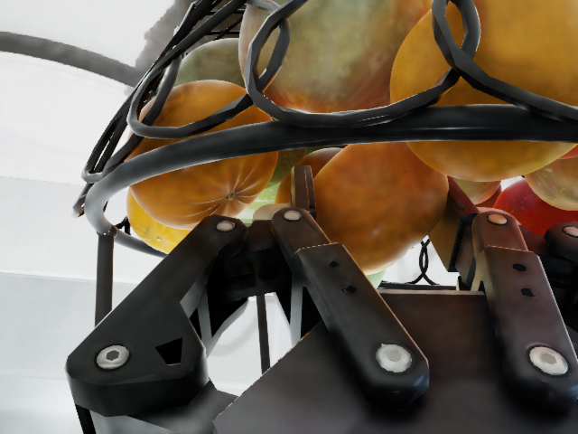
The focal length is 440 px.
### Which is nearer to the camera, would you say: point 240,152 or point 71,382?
point 71,382

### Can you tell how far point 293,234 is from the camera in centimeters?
11.3 centimeters

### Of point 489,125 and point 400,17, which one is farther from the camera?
point 400,17

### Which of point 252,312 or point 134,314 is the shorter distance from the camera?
point 134,314

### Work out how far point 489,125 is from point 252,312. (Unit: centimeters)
45.0 centimeters

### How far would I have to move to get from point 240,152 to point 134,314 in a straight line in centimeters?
4.3 centimeters

